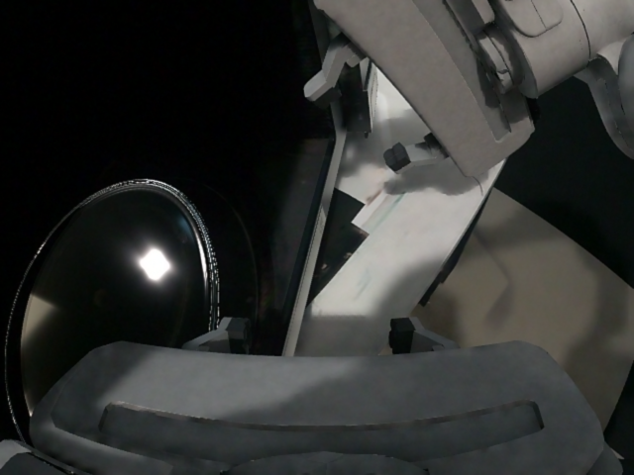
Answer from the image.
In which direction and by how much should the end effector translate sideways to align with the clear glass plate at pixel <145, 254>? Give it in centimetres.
17.6 cm to the left.
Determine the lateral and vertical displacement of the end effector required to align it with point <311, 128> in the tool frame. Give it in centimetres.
0.7 cm to the left, 12.5 cm up.
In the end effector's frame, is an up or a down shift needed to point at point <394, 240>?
Up.
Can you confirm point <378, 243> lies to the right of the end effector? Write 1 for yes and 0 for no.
1
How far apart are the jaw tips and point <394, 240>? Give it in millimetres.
159 mm.
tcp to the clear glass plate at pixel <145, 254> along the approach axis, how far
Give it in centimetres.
11.7 cm.
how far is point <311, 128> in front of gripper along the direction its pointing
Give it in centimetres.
16.2 cm.
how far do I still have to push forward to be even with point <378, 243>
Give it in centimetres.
14.0 cm.
